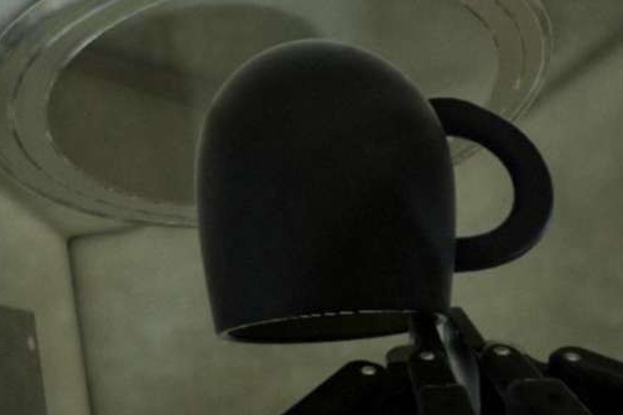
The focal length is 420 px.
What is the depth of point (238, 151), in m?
0.130
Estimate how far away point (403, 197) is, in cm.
12.9
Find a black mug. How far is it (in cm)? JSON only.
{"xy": [287, 159], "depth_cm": 12.4}
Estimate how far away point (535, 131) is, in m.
0.306
